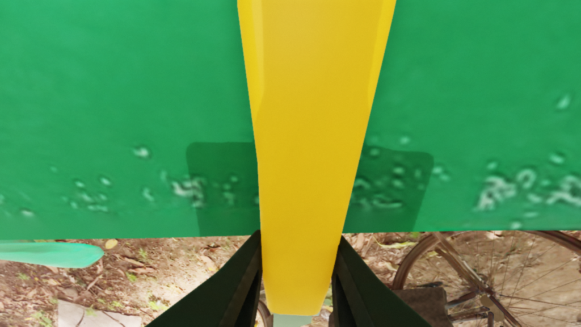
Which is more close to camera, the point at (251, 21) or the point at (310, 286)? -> point at (251, 21)
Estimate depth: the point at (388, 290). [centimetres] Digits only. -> 6.6
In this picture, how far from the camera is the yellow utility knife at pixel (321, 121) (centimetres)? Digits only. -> 6.8
